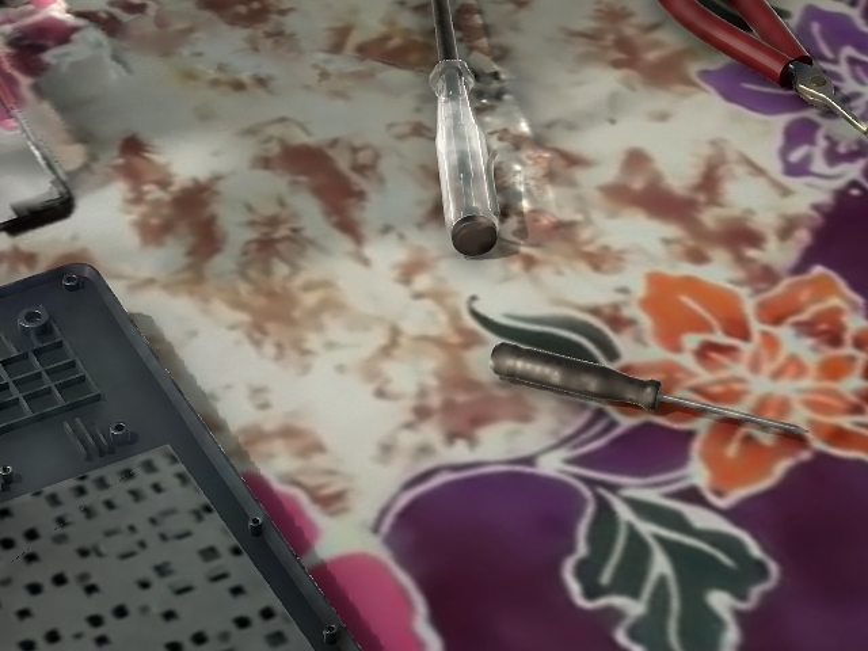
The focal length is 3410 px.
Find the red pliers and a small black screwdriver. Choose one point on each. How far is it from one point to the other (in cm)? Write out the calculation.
Red pliers: at (775, 38), depth ≈ 111.4 cm
Small black screwdriver: at (503, 358), depth ≈ 100.0 cm
Gap across the image ≈ 13.8 cm
Depth gap = 111.4 - 100.0 = 11.4 cm
Total distance = √(gap across the image² + depth gap²) = √(13.8² + 11.4²) = 17.9 cm
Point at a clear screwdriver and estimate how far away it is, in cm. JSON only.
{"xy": [475, 206], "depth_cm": 104.1}
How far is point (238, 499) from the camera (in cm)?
94.2
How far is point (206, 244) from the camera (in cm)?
105.3
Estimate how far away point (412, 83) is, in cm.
111.3
